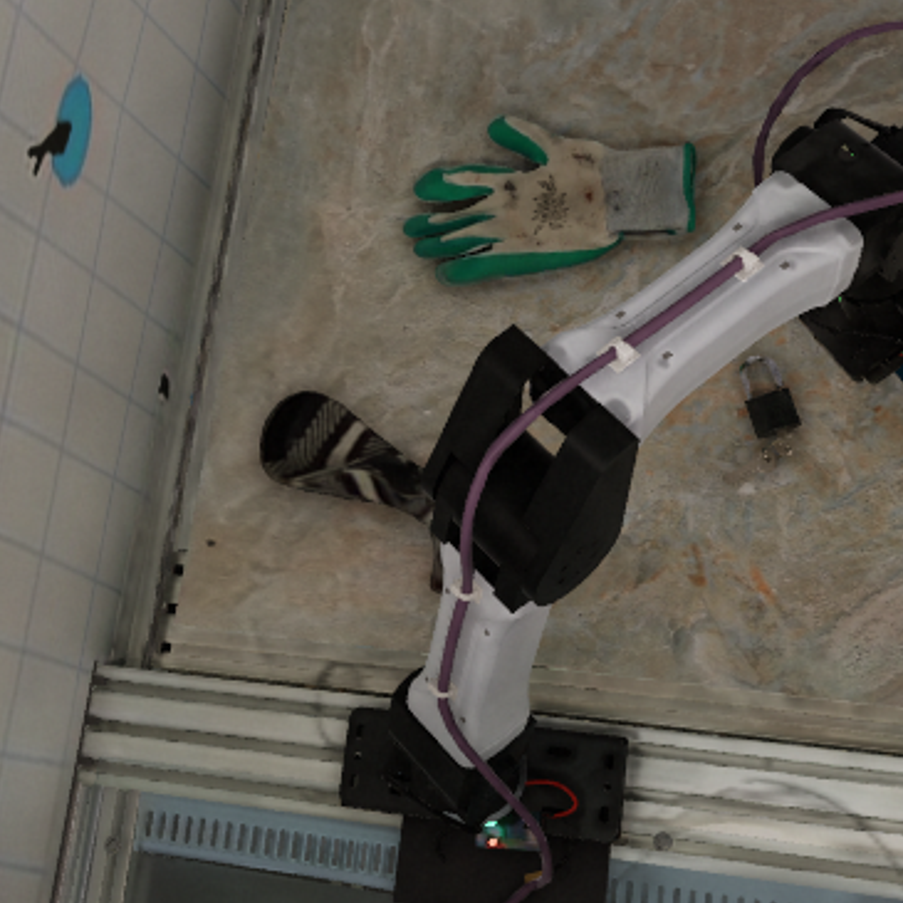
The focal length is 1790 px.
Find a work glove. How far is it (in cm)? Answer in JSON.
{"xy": [580, 174], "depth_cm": 136.0}
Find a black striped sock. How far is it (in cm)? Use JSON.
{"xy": [345, 451], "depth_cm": 136.1}
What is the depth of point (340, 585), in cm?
133.2
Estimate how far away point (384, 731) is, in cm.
126.7
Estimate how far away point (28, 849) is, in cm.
128.8
